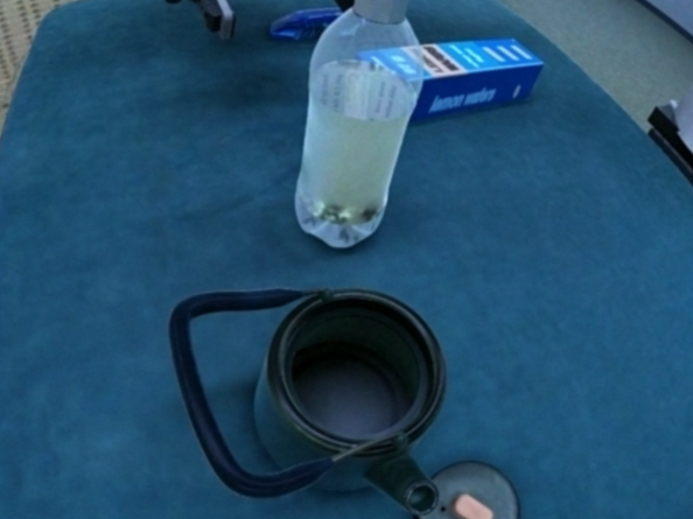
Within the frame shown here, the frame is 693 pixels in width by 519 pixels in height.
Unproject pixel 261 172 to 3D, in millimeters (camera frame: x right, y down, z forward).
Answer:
(-63, -65, 334)

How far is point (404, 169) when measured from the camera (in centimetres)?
35.8

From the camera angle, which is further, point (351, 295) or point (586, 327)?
point (586, 327)

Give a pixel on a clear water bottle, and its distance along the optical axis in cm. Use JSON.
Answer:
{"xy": [341, 138], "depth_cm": 22.5}

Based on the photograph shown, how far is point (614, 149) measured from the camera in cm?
43.9

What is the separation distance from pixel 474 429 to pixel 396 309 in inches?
3.91

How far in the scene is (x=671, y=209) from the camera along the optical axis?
39.9cm

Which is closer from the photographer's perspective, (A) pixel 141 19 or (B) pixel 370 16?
(B) pixel 370 16

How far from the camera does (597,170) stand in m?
0.408

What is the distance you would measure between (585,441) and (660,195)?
30.8 cm

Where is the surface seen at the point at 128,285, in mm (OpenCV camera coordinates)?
(-135, 17, 262)

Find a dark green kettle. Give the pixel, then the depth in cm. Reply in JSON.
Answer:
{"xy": [345, 385], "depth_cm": 24.2}

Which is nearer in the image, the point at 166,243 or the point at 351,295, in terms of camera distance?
the point at 351,295

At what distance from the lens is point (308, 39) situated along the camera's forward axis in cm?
46.4

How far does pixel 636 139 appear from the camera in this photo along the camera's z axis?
1.529 ft

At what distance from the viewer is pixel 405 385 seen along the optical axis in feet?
0.810

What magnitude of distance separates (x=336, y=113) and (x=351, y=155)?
2.7cm

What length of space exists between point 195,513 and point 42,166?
285 millimetres

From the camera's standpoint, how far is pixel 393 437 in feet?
0.539
